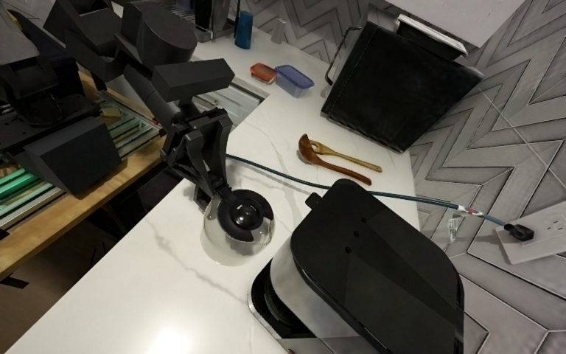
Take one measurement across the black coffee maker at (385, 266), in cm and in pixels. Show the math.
True size ~ 20.3 cm
Edge pixels: (265, 266), (453, 266)
Apparent size = 453 - 265 = 188 px
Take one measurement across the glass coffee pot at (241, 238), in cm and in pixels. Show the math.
True size ~ 12.6 cm
Edge pixels: (210, 258), (245, 189)
Apparent size = sqrt((245 - 210)**2 + (258 - 189)**2) = 77 px
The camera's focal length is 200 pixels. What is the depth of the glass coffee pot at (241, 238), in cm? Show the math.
Depth = focal length * true size / apparent size = 200 * 12.6 / 77 = 32.7 cm
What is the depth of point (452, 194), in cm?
55.0
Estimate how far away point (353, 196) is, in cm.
23.3
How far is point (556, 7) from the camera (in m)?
0.525
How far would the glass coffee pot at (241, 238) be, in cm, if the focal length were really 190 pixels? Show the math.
Depth = focal length * true size / apparent size = 190 * 12.6 / 77 = 31.1 cm
